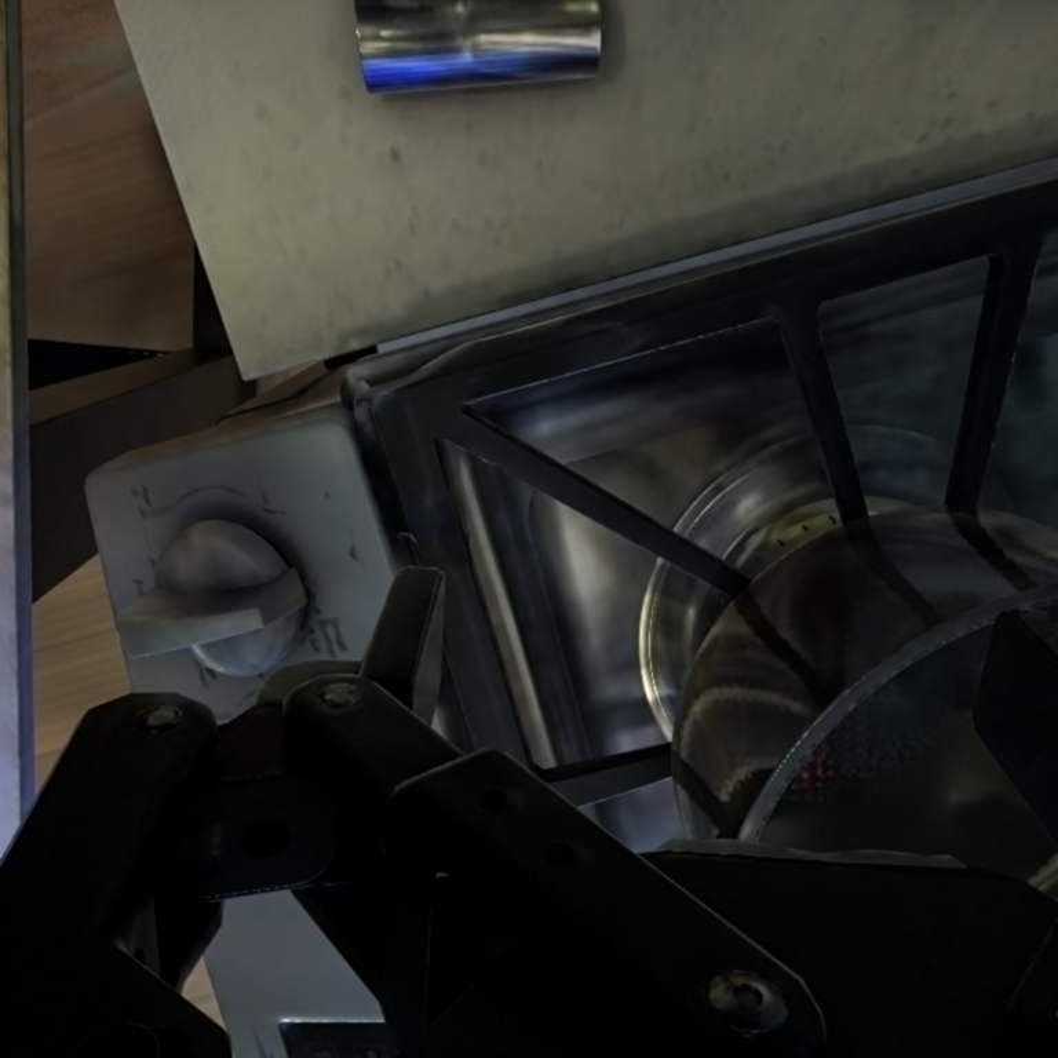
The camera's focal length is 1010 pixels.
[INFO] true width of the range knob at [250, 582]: 2 in
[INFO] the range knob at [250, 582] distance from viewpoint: 12 in
